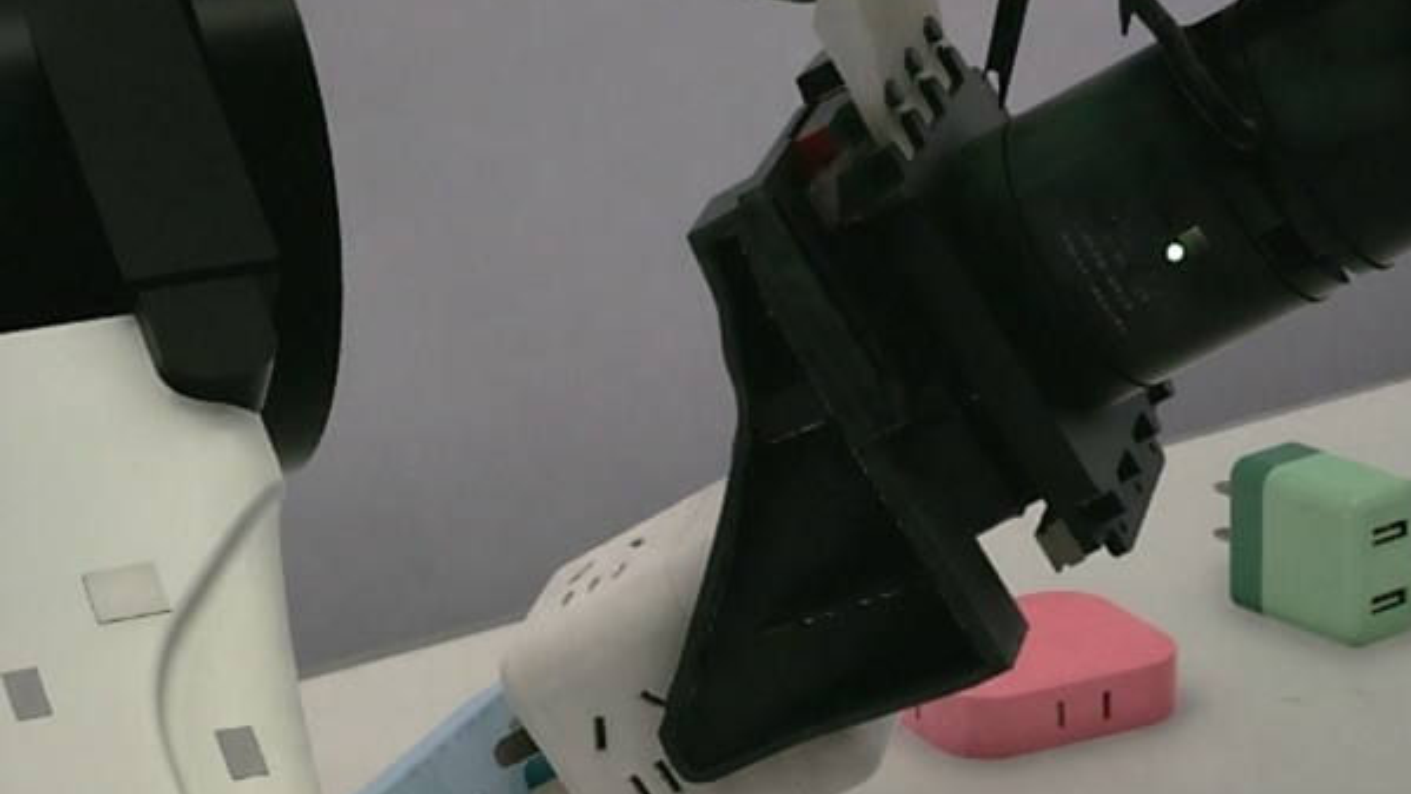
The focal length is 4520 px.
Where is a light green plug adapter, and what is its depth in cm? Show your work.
Pixel: (1313, 505)
Edges: (1290, 626), (1347, 457)
Span in the image = √((1347 − 1290)² + (626 − 457)²) = 178 px
Real span ≈ 4.5 cm
Distance from the camera = focal length × real span / span in the image = 4520 × 4.5 / 178 = 114.3 cm
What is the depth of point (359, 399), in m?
1.16
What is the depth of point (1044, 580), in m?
1.18
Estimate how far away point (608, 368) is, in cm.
120.4
